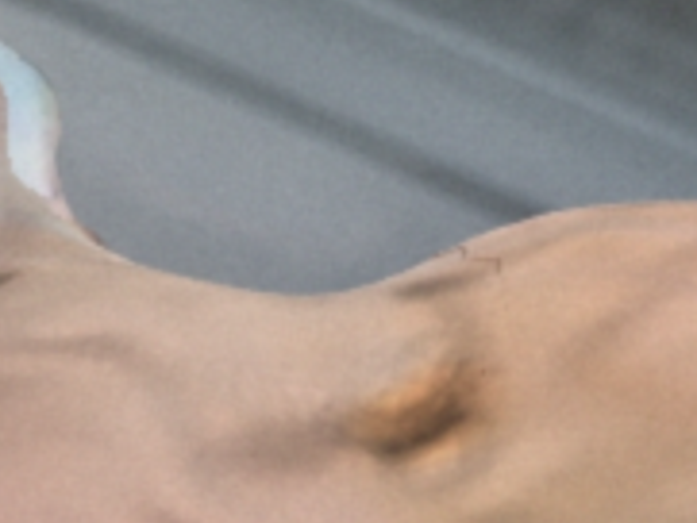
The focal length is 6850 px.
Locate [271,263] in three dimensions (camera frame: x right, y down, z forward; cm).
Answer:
(-0.6, 0.0, 51.7)

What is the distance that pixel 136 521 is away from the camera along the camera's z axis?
18.22 inches

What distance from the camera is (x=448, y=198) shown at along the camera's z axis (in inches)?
20.69

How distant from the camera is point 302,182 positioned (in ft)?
1.73

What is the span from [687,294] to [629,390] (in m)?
0.01

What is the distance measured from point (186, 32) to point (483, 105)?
0.03 m

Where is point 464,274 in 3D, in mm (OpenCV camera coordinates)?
(8, 1, 499)

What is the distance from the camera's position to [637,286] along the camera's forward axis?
492 millimetres

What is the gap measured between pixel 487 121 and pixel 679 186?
0.02 meters

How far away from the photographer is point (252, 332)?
48.9 centimetres

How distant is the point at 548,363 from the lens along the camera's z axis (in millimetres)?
486

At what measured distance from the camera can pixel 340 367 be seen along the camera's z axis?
488 millimetres

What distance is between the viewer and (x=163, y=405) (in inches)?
18.74

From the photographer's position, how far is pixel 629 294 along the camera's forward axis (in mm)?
491

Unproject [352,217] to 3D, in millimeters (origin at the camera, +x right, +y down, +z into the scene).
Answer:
(0, -3, 523)
